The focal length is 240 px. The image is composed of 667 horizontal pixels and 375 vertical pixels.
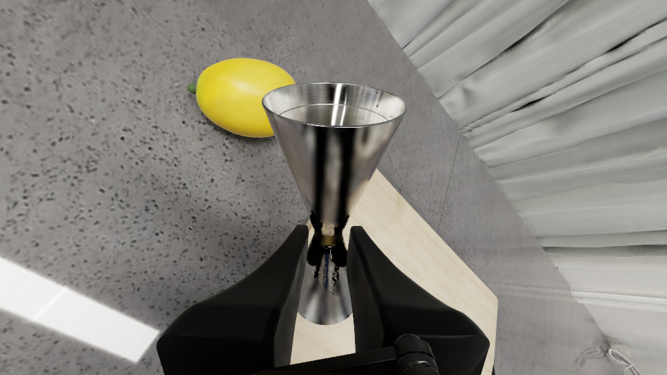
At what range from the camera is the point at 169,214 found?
0.594ft

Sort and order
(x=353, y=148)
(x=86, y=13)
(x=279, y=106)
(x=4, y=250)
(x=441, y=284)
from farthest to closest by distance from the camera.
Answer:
(x=441, y=284), (x=86, y=13), (x=4, y=250), (x=279, y=106), (x=353, y=148)

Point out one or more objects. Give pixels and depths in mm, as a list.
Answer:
- silver metal jigger (328,165): 72 mm

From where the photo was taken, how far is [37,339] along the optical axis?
0.132 metres

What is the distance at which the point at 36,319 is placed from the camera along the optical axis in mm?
134

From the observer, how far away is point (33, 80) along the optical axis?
154 millimetres

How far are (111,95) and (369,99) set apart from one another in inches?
7.76

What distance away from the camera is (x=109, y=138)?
0.558 ft

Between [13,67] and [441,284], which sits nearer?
[13,67]

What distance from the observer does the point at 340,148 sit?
2.63 inches

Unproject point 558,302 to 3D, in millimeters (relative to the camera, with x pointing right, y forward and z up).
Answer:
(605, 654, -309)

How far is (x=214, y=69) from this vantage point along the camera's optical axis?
0.174 metres

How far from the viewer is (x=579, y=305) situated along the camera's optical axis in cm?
76.8

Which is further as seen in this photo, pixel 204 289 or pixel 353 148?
pixel 204 289

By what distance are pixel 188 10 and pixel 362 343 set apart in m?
0.298

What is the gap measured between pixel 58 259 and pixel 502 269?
633 millimetres

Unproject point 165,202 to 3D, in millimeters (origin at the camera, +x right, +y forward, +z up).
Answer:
(-127, 181, -12)

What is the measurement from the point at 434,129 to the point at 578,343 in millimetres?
767
